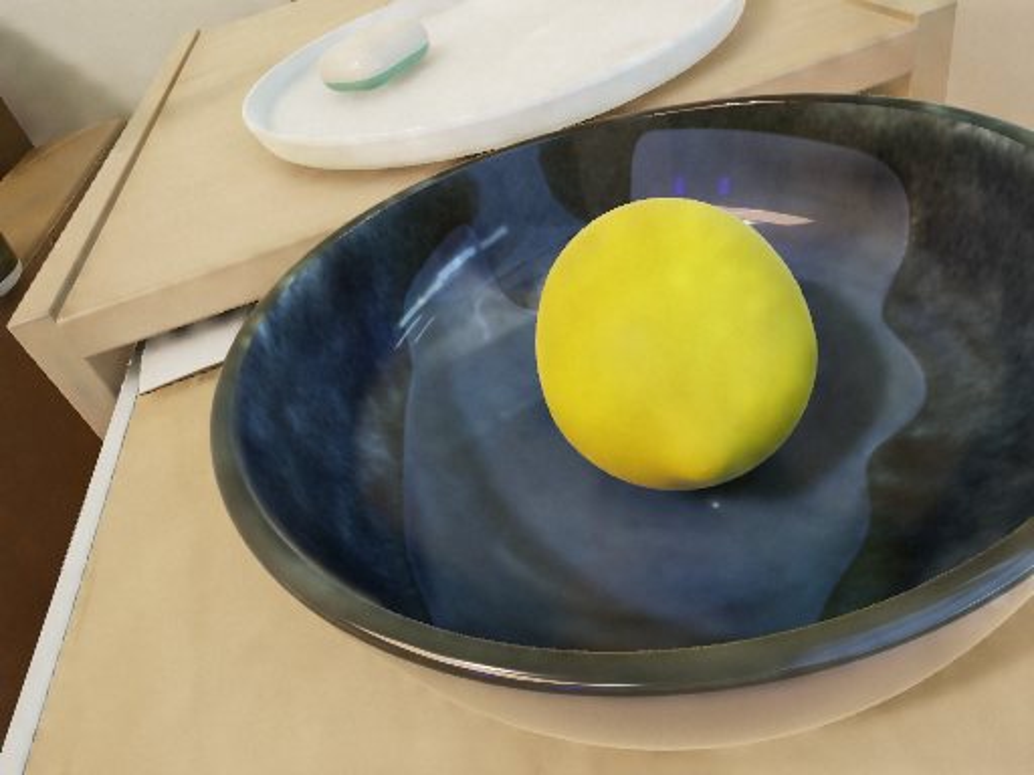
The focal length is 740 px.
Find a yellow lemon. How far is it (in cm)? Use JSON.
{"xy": [671, 293], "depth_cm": 14.3}
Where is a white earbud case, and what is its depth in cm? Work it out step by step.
Position in the image: (384, 41)
Edges: (325, 85), (424, 26)
Size in pixels = √((424 − 325)² + (85 − 26)²) = 115 px
Physical size ≈ 6.2 cm
Distance from the camera = focal length × physical size / size in pixels = 740 × 6.2 / 115 = 39.9 cm
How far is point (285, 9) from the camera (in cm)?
69.0
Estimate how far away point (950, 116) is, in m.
0.18
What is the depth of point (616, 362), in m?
0.14
